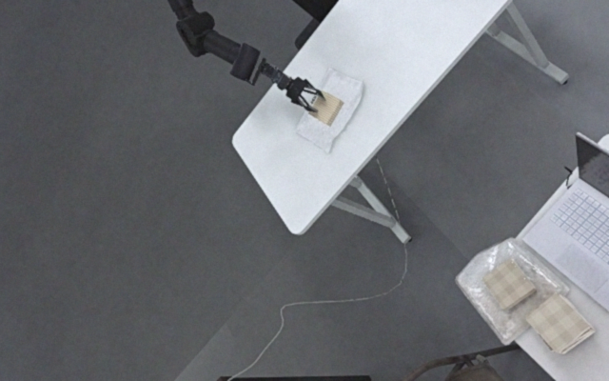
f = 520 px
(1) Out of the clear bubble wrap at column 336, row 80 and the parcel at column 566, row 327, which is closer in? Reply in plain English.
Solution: The parcel is nearer the lens.
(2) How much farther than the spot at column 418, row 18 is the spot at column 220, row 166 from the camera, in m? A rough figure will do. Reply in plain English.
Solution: My estimate is 1.7 m.
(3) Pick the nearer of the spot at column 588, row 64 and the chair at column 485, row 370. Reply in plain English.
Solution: Pretty sure it's the chair at column 485, row 370.
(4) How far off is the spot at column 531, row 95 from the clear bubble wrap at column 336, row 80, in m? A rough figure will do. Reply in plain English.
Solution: Roughly 0.9 m.
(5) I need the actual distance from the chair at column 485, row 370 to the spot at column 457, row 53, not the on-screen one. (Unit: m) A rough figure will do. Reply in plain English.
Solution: roughly 1.0 m
